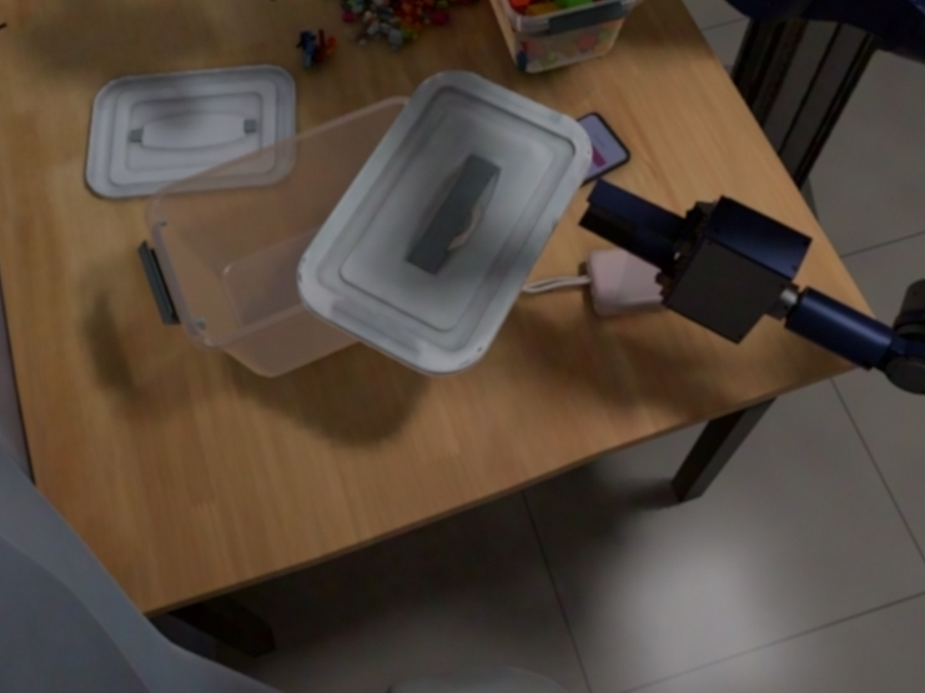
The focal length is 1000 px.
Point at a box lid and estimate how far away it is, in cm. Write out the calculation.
Pixel: (523, 184)
Opposite edges: (360, 170), (533, 268)
Span in the image = √((533 - 360)² + (268 - 170)²) = 199 px
True span ≈ 19.6 cm
Depth = focal length · true span / span in the image = 1000 · 19.6 / 199 = 98.5 cm
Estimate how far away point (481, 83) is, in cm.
104.0
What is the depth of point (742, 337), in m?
0.932
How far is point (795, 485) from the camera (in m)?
1.729
